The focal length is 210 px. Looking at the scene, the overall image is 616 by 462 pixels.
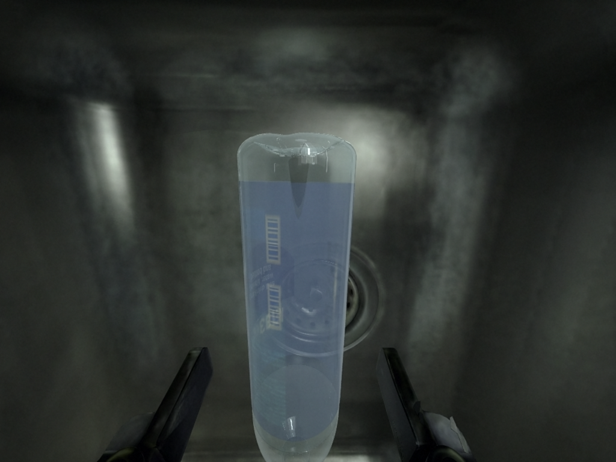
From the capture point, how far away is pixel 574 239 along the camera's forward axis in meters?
0.100

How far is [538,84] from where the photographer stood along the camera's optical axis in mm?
115

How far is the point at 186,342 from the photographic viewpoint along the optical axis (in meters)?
0.201

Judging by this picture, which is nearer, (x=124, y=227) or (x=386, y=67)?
(x=386, y=67)

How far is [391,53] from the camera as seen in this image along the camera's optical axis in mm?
136

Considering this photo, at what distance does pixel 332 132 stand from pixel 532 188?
125 mm

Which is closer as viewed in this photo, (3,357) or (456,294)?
(3,357)

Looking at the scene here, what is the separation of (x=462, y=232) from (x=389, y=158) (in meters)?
0.079

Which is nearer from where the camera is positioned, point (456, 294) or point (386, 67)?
point (386, 67)

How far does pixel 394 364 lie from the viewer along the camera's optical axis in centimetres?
9.4

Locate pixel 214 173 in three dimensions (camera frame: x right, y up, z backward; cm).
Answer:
(-7.3, 4.5, -16.6)

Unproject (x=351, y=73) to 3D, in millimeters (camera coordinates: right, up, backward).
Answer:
(29, 107, -144)

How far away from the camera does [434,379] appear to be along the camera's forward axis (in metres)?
0.196

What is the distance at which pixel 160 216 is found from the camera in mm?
172

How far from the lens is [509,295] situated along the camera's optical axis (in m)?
0.131

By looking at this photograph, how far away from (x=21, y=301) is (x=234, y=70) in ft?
0.610

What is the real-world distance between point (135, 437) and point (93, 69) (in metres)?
0.203

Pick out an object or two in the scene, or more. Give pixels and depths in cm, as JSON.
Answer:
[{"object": "clear water bottle", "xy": [292, 273], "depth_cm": 11.1}]
